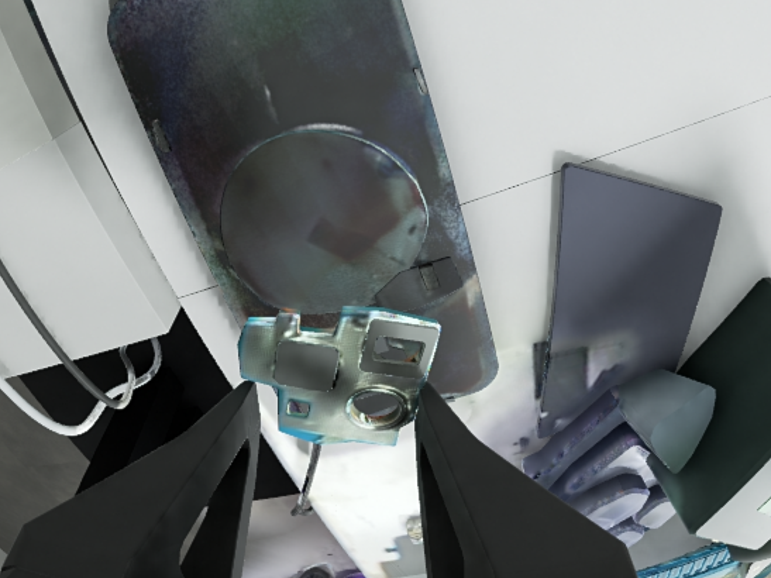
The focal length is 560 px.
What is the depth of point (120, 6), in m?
0.131
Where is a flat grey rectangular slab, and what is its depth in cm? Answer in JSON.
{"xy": [633, 291], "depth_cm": 17.4}
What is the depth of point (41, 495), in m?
1.466
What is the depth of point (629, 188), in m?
0.158
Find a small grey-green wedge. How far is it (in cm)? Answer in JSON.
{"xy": [675, 434], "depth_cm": 16.2}
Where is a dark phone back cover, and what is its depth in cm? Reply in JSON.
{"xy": [281, 27], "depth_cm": 13.6}
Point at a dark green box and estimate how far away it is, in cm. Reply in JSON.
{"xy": [726, 482], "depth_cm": 14.8}
